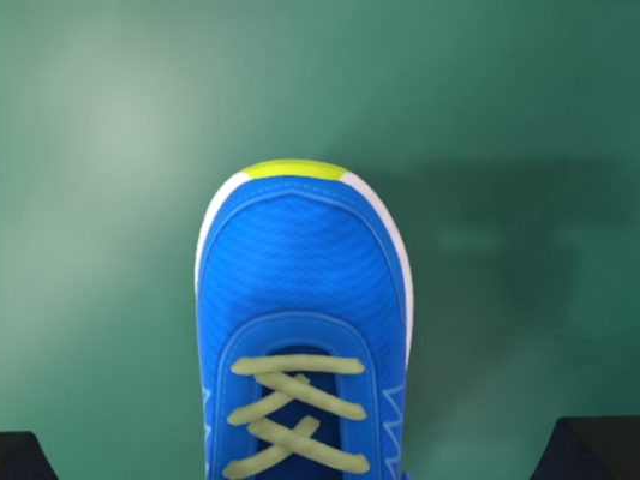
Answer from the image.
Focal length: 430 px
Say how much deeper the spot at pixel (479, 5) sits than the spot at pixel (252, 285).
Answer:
Roughly 0.070 m farther from the camera.
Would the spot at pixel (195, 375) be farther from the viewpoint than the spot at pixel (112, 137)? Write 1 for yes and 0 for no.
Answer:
1
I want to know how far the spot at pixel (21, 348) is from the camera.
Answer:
Its depth is about 0.214 m.
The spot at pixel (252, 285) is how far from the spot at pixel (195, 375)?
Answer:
The distance is about 0.131 m.
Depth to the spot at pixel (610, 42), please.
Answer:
Roughly 0.190 m.
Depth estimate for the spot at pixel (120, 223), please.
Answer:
Estimated at 0.201 m.
